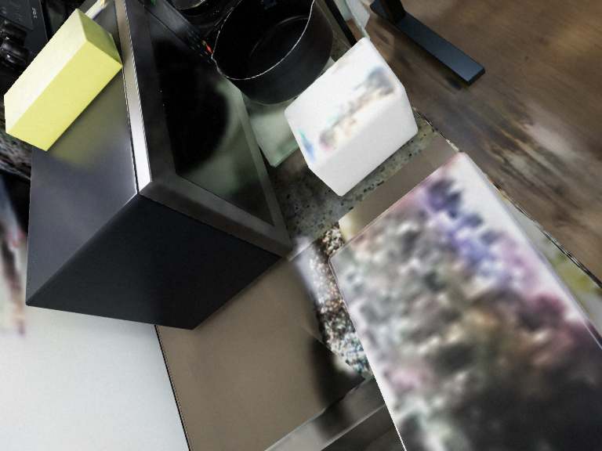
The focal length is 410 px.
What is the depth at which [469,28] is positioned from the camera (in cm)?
163.1

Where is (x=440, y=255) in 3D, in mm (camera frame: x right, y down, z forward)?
(148, 32, 434)

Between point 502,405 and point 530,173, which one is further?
point 530,173

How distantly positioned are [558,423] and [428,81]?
1537 millimetres

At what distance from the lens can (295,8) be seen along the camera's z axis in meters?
0.790

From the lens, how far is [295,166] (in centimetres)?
72.6

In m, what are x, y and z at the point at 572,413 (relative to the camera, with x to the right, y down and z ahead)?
(0.223, 0.155, 0.338)

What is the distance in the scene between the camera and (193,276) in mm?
589

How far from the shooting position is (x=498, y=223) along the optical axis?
1.364ft

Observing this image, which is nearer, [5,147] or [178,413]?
[178,413]

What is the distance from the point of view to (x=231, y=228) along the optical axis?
1.794ft

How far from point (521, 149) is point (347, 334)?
112.5 centimetres

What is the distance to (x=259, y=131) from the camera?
78.9 centimetres

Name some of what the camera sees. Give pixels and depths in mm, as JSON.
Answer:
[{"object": "stove knob", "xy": [12, 52], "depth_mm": 812}, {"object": "yellow box", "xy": [89, 61], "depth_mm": 527}, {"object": "white container", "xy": [352, 120], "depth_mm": 561}]

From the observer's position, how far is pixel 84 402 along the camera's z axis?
1.840 feet

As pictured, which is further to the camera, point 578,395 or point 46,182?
point 46,182

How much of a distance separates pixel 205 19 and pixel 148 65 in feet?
1.448

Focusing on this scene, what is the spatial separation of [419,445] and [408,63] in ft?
5.403
